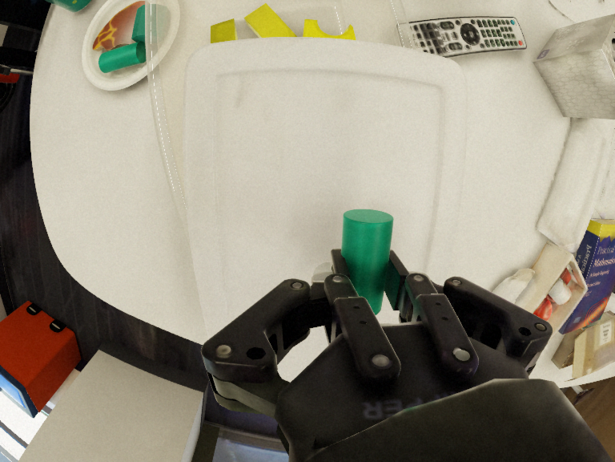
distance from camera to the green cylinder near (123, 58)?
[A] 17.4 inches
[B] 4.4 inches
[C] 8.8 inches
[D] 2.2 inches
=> C
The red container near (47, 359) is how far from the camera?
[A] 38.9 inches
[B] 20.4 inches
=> A
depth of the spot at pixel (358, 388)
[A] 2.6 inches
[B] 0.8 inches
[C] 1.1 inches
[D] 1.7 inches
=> A
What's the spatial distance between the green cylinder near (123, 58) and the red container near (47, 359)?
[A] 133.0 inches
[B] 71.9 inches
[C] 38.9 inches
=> B
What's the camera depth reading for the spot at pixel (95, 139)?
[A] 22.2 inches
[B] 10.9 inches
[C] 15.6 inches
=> B
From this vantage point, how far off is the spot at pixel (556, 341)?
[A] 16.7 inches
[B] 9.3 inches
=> A
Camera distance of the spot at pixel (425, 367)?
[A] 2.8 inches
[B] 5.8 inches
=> A
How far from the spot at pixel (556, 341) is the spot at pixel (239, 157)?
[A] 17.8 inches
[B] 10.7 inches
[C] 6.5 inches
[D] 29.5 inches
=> D
